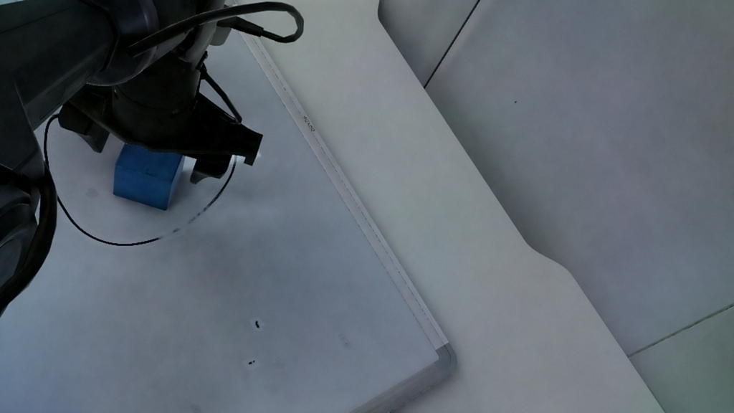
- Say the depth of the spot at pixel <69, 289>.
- 587 mm
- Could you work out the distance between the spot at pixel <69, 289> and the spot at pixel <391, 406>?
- 294 mm
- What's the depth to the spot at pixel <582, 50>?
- 697 mm
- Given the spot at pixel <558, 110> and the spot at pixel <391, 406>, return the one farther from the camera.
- the spot at pixel <558, 110>
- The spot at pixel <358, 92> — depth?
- 824 mm
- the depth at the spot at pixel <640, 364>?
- 762 mm
